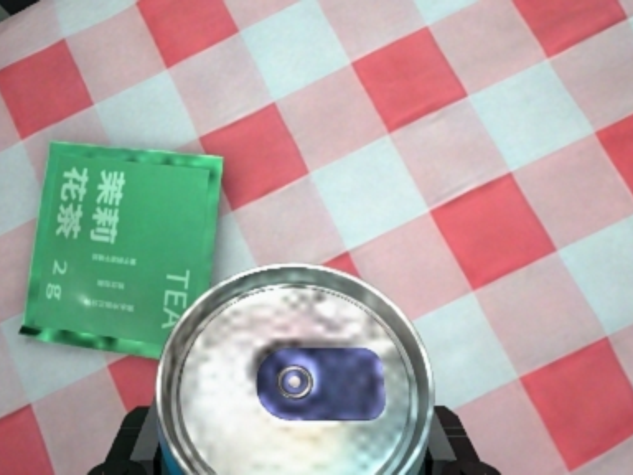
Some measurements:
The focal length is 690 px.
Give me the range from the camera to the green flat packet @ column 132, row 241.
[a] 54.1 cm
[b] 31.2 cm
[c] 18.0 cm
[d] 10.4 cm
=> [b] 31.2 cm
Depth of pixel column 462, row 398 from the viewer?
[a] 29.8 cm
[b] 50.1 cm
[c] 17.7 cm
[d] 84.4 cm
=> [a] 29.8 cm
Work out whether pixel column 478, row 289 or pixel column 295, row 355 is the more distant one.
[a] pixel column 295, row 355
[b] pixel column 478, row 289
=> [b] pixel column 478, row 289
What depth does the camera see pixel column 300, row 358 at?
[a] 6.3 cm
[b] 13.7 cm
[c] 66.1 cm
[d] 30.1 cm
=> [b] 13.7 cm
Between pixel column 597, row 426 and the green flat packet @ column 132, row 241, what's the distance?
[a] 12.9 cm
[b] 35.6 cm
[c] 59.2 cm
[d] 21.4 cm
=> [d] 21.4 cm
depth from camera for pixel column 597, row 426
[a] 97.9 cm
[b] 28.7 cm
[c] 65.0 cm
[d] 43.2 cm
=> [b] 28.7 cm
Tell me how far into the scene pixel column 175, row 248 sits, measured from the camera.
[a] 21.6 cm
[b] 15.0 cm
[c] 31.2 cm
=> [c] 31.2 cm
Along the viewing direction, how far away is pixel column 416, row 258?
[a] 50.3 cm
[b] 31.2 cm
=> [b] 31.2 cm
